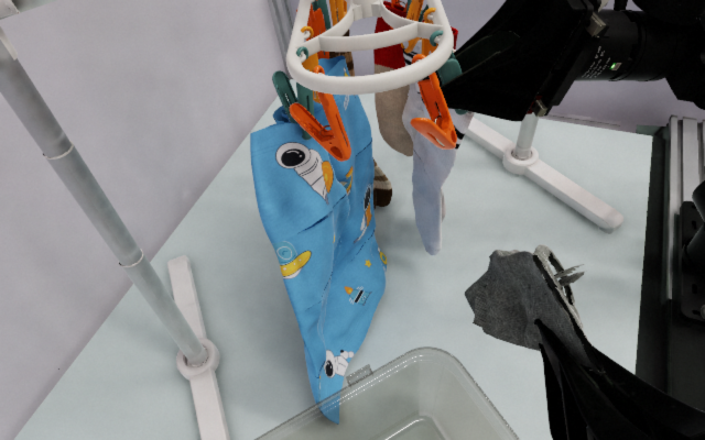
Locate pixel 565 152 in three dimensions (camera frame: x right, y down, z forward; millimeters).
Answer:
(363, -115, 838)

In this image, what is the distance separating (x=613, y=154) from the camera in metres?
0.822

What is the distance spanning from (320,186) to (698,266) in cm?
52.3

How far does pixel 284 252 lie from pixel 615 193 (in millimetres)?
570

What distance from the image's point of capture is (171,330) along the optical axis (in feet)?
1.866

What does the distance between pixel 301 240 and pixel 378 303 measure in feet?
0.833

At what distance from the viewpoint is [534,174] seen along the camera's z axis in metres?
0.788

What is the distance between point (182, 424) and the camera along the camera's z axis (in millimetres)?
617

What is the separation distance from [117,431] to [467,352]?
0.455 m

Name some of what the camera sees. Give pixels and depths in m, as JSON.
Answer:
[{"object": "white hanger", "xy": [299, 63], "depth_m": 0.372}, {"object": "grey sock", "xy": [516, 276], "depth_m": 0.357}]

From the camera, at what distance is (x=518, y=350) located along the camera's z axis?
0.628 m

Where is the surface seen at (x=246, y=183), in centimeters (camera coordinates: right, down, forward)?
(-19.0, -6.6, 87.8)

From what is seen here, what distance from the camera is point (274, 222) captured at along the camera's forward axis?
447 mm

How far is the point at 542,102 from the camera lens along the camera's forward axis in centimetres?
40.9

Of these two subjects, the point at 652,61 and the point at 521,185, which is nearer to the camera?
the point at 652,61

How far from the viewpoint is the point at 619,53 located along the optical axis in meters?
0.390

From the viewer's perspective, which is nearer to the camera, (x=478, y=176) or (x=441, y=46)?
(x=441, y=46)

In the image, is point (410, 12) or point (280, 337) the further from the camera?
point (280, 337)
